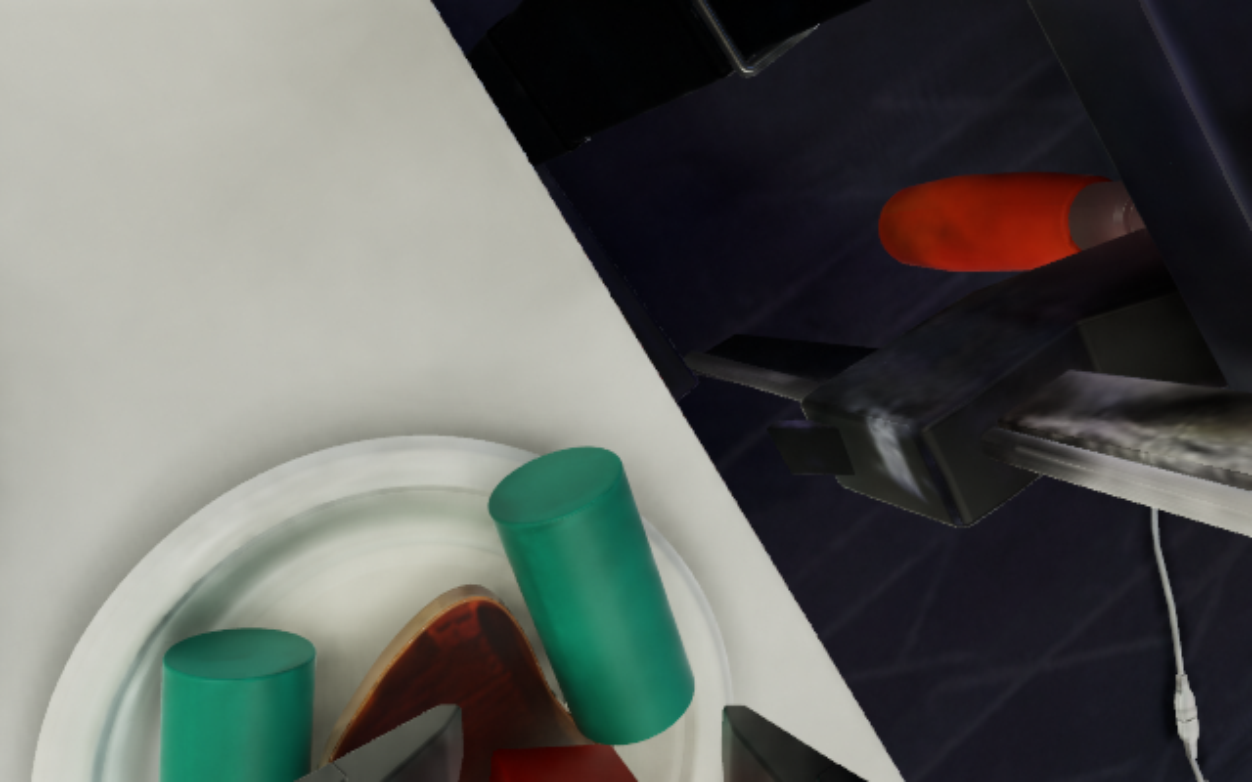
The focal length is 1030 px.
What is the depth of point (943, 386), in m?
0.167
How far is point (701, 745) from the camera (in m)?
0.249
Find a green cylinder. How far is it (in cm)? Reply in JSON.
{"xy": [548, 540], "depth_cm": 20.2}
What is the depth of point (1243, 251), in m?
0.121
